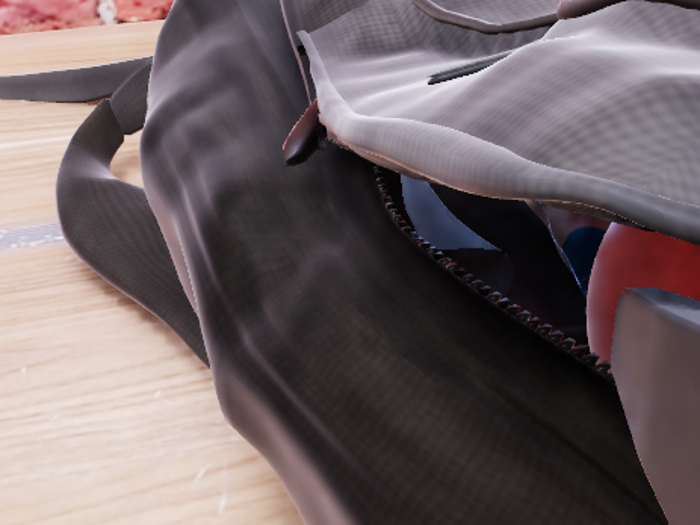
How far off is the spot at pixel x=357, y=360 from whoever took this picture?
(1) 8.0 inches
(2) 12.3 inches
1

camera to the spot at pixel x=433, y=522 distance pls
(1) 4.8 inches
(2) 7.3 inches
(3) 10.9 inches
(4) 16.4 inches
2

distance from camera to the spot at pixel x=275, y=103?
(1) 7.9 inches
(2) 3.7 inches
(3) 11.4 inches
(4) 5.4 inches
3

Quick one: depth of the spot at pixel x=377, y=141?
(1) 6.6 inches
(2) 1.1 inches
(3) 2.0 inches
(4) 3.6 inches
1

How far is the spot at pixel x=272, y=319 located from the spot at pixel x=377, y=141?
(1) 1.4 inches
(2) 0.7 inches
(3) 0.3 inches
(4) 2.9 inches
4

